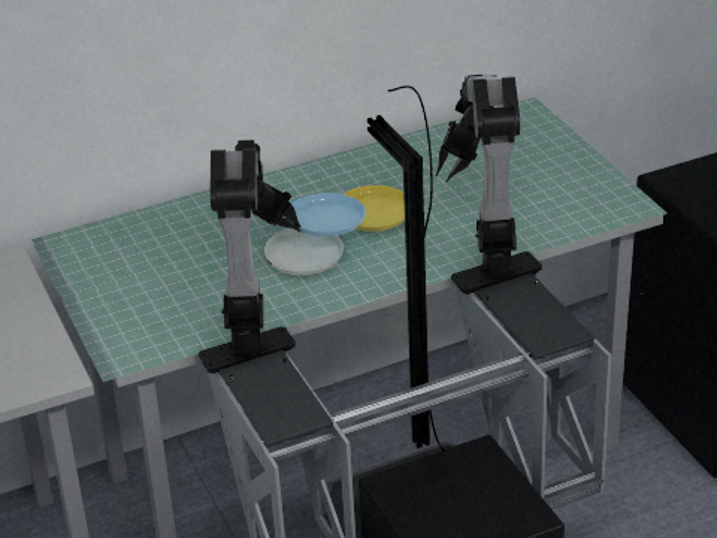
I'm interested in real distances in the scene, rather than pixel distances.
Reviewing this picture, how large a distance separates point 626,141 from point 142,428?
5.606ft

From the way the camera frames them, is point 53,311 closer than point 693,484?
Yes

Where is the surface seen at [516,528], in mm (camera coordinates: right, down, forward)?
(319, 524, 3253)

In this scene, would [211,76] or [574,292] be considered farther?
[574,292]

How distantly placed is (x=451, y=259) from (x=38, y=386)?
3.206 feet

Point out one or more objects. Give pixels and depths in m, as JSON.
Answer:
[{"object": "light blue plate", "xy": [312, 214], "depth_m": 3.695}]

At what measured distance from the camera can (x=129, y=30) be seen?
3622mm

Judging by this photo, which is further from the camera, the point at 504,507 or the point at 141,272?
the point at 141,272

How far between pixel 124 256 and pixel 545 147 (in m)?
1.10

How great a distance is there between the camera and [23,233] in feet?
12.38

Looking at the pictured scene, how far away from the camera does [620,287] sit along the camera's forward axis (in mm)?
3914

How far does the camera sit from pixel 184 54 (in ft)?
12.20

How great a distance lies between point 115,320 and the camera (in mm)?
3523

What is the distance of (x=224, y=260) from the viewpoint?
12.122 ft

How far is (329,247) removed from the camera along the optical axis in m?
3.72

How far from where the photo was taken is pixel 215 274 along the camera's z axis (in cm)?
365.2

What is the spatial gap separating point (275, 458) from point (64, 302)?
70.2 centimetres

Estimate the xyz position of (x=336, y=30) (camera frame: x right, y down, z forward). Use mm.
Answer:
(-52, -574, 3871)
